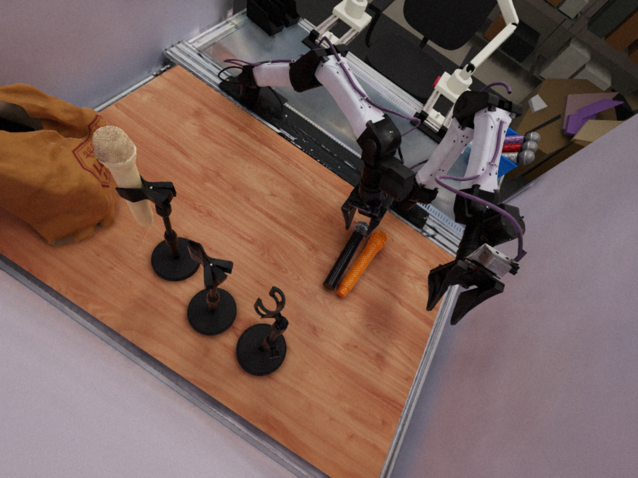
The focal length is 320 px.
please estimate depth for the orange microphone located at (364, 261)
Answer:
~887 millimetres.
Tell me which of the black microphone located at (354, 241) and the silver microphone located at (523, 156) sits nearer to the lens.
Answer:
The black microphone.
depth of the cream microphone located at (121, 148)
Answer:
~417 millimetres.
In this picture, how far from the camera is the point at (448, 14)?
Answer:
~1836 millimetres.
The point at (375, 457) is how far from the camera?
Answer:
~726 millimetres.
